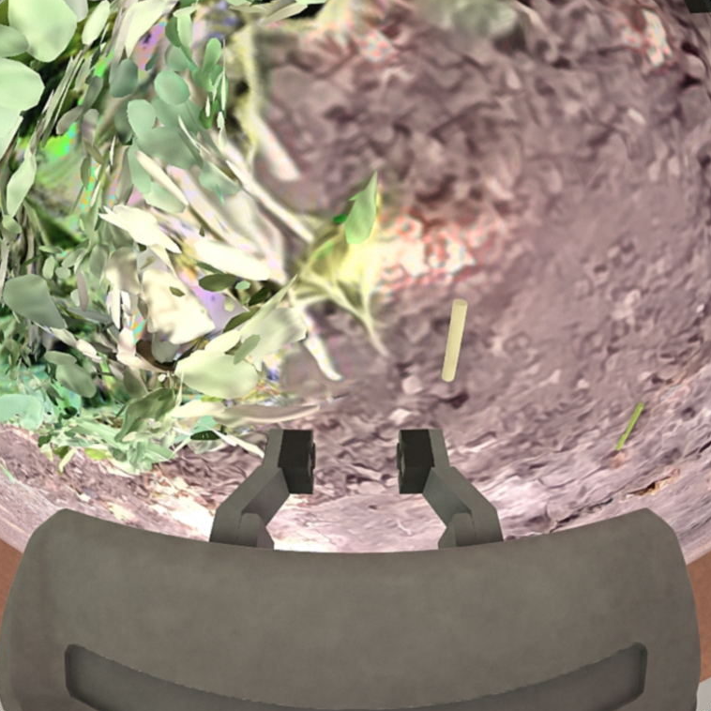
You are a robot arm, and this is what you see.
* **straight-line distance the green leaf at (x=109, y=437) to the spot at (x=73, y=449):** 16.2 cm.
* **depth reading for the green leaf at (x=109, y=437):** 20.3 cm.
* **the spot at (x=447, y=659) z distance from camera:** 5.1 cm.
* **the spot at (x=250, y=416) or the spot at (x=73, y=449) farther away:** The spot at (x=73, y=449).
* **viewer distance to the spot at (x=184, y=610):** 5.7 cm.
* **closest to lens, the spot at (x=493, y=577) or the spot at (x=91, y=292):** The spot at (x=493, y=577).
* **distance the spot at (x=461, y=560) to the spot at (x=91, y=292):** 23.5 cm.
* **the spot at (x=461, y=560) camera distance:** 7.0 cm.
